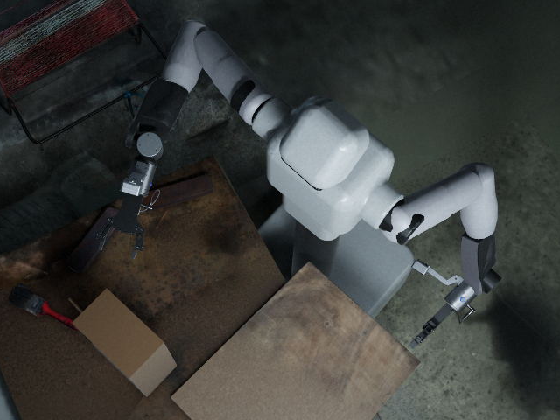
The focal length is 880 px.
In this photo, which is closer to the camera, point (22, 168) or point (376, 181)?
point (376, 181)

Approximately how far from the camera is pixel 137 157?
2081 millimetres

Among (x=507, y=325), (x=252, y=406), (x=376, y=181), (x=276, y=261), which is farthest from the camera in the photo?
(x=507, y=325)

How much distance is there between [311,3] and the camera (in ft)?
11.830

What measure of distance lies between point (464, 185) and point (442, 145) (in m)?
1.350

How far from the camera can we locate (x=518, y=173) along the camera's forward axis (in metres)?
3.341

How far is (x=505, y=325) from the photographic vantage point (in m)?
3.120

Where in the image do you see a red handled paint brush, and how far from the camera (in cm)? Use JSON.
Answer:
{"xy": [23, 292], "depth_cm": 241.0}

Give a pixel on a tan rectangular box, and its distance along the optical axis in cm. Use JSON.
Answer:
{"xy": [109, 318], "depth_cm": 208.8}

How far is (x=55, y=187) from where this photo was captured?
3.288 m

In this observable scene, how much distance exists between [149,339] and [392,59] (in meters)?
1.865

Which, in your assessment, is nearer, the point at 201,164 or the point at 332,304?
the point at 332,304

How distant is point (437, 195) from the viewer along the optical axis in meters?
1.996

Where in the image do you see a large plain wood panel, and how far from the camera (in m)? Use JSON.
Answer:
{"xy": [302, 378], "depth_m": 2.332}

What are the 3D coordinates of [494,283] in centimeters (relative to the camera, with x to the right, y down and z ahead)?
(56.6, 19.2, 231.7)

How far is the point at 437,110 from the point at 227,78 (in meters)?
1.547

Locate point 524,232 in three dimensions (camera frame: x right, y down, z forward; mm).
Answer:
(904, 82, 3252)

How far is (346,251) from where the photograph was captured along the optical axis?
9.610 feet

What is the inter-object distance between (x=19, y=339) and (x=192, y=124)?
127.7cm

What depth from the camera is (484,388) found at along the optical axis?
3.042m
